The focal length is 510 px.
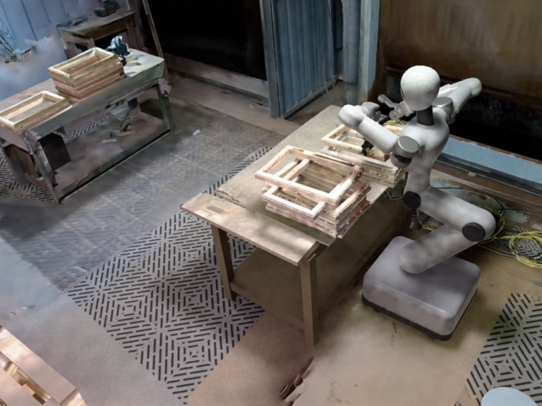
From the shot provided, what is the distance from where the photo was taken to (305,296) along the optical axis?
2786 mm

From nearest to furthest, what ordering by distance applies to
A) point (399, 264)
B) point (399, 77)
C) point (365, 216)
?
point (399, 264) < point (365, 216) < point (399, 77)

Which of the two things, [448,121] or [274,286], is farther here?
[274,286]

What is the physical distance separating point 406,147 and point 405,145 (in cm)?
1.3

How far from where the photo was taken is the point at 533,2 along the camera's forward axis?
11.223 ft

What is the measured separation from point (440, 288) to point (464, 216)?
55.7 centimetres

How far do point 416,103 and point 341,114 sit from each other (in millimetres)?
345

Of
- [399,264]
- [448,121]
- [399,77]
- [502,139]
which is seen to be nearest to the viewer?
[448,121]

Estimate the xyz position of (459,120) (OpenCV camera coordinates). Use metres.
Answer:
(1.599, -0.699, 4.364)

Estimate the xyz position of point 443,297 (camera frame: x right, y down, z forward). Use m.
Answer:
(0.976, 0.533, 2.902)

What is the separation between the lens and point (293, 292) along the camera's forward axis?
3153mm

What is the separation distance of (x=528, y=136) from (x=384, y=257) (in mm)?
1846

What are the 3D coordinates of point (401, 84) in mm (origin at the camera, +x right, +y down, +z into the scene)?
(608, -552, 2384)

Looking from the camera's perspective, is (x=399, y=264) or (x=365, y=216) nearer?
(x=399, y=264)

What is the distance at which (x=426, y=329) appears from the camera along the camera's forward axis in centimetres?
295.2

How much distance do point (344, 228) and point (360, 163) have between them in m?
0.52

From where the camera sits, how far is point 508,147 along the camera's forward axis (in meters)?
3.99

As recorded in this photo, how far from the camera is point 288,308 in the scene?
306.4cm

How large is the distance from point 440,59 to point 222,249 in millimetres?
2370

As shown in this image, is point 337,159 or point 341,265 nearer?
point 337,159

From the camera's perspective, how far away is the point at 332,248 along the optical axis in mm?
3423

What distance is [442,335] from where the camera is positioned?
290.7 cm

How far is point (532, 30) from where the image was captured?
3.52 metres
